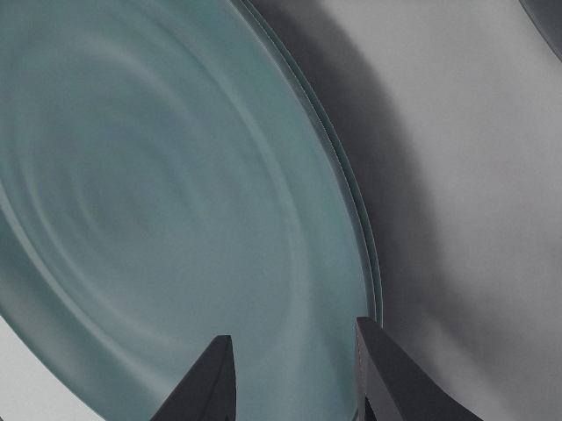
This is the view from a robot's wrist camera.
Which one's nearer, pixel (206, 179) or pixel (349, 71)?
pixel (349, 71)

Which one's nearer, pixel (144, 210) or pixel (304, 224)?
pixel (304, 224)

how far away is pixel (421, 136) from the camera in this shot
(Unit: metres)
0.119

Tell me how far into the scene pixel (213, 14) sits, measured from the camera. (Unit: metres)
0.108

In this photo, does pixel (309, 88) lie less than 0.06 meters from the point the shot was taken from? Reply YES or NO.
NO

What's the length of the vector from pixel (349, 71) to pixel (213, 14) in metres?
0.031

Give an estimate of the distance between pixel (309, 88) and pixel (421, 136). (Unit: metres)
0.029

